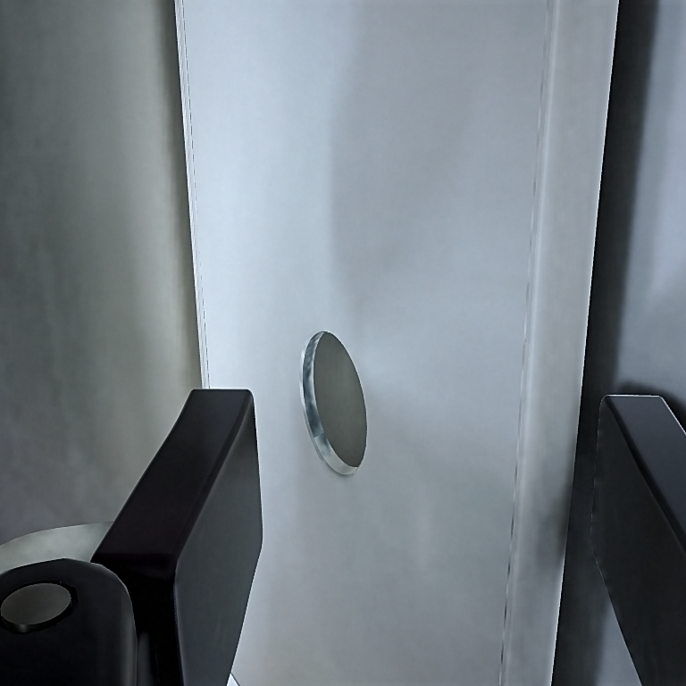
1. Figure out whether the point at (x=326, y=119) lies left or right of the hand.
Left
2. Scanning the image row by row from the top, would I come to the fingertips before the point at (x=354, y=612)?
Yep
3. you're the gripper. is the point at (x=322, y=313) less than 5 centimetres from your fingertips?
Yep
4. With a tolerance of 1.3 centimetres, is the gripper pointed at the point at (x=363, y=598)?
Nope
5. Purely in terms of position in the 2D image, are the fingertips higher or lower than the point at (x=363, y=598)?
Higher
